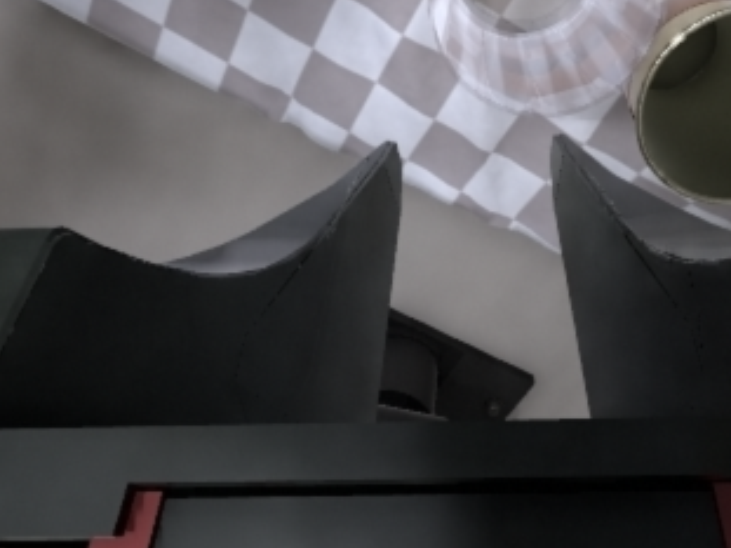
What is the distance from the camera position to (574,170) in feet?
0.35

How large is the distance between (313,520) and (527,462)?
0.01 meters

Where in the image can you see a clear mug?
(577, 12)

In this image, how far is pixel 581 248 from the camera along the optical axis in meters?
0.11

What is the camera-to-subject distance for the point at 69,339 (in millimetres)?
43

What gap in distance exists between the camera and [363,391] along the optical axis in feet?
0.40

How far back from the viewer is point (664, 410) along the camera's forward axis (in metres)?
0.07

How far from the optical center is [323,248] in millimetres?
91

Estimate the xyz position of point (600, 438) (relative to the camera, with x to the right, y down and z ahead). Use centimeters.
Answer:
(1.1, 0.7, 2.8)

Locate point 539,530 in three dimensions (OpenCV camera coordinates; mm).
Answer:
(9, 11, 29)

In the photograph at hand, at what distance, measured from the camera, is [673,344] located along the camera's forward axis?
63mm

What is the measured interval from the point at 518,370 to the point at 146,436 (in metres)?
0.49

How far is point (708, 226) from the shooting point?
74 mm
